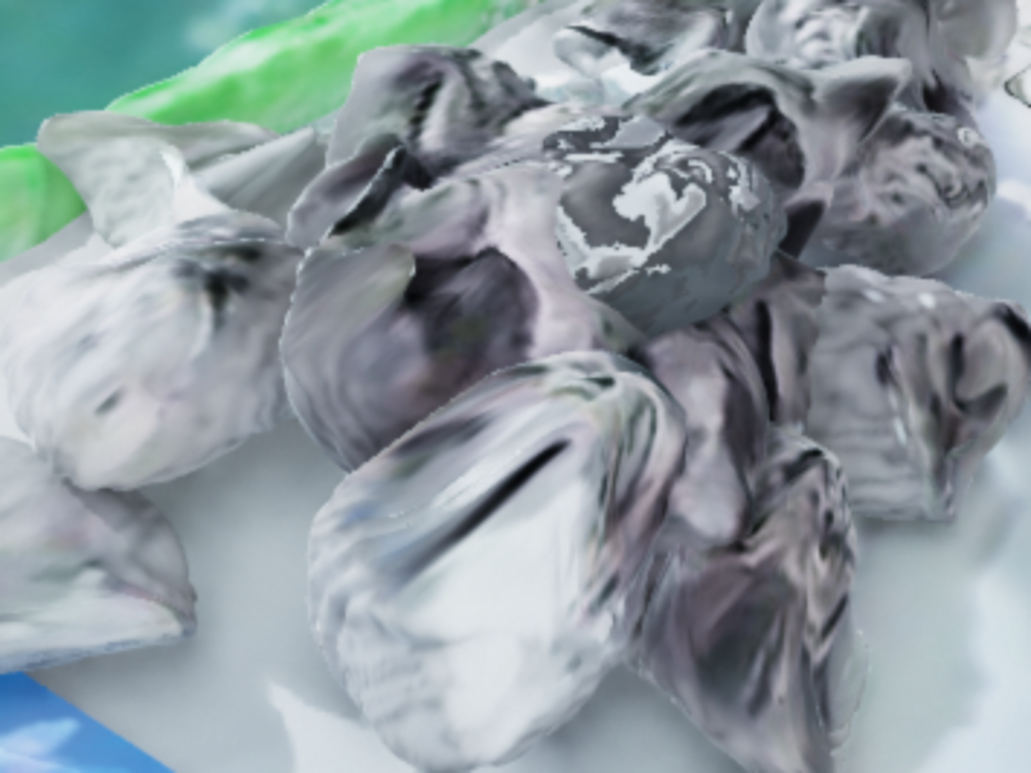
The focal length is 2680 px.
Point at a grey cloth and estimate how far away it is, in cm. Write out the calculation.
Pixel: (439, 306)
Endpoints: (281, 347), (554, 237)
Size in the image = √((554 − 281)² + (347 − 237)²) = 294 px
True size ≈ 9.0 cm
Distance = focal length × true size / size in the image = 2680 × 9.0 / 294 = 82.0 cm
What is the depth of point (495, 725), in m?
0.788
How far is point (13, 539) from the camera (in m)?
0.827
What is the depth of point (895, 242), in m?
0.977
